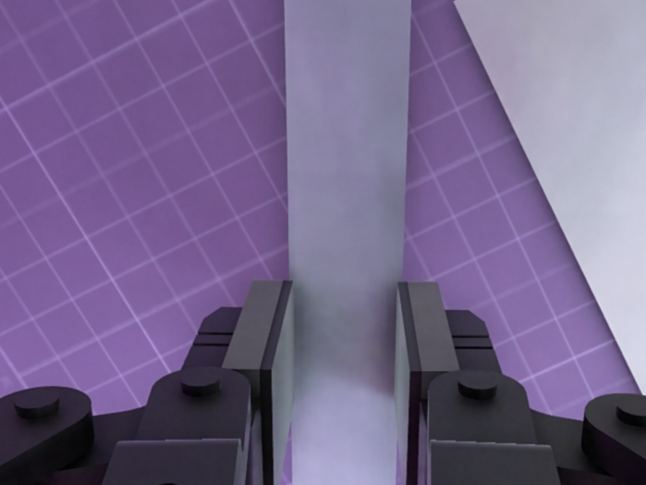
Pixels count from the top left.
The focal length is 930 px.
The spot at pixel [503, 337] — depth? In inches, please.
Roughly 7.8in.
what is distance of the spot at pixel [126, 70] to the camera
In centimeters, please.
Roughly 18.6cm.
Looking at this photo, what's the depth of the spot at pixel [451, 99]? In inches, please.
Roughly 7.3in.
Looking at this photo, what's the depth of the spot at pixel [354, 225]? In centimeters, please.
Roughly 15.1cm.
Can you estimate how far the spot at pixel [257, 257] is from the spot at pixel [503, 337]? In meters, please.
Roughly 0.055m.
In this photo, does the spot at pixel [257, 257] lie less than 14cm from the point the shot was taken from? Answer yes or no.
No.
